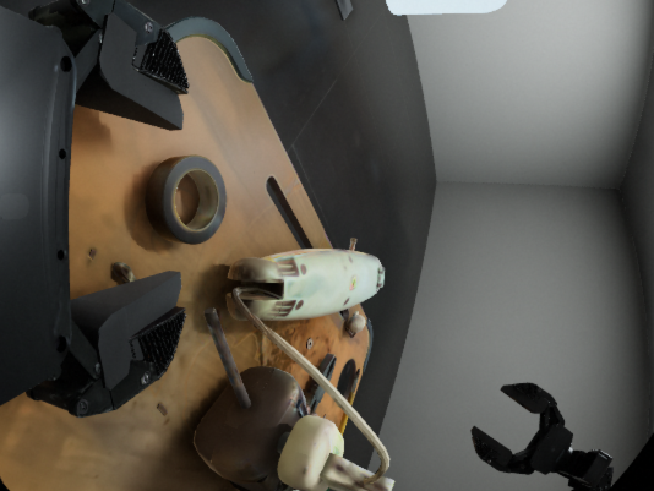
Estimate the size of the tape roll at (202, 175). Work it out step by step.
Actual size ≈ 5.3 cm
Edges: (185, 155), (185, 243)
Size in the image = 243 - 155 = 88 px
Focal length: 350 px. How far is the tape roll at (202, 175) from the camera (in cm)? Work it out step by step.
Depth = focal length · actual size / size in the image = 350 · 5.3 / 88 = 21.1 cm
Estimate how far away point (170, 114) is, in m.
0.156
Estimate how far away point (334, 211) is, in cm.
166.4
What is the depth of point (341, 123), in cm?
168.9
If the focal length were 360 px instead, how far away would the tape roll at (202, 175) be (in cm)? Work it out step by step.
Depth = focal length · actual size / size in the image = 360 · 5.3 / 88 = 21.7 cm
